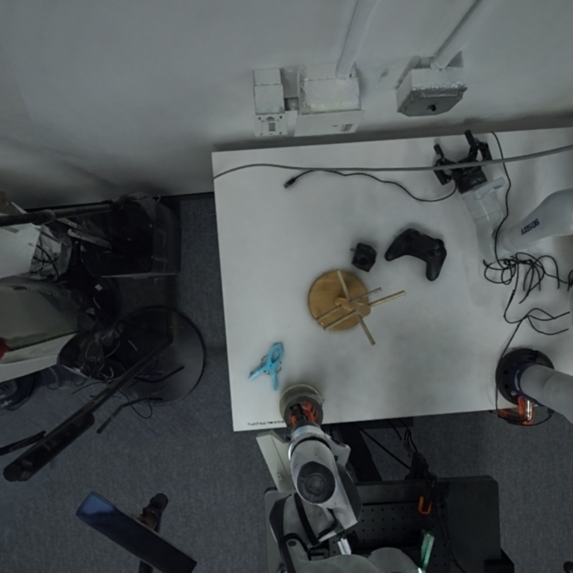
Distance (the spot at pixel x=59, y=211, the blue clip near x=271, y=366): 692 millimeters
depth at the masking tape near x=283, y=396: 1140 millimeters
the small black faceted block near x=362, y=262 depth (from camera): 1114 millimeters
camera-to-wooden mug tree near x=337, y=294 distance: 1149 millimeters
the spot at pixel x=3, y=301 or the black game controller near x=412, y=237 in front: the black game controller near x=412, y=237
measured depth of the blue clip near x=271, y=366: 1140 millimeters
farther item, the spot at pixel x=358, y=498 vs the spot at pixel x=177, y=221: the spot at pixel x=177, y=221
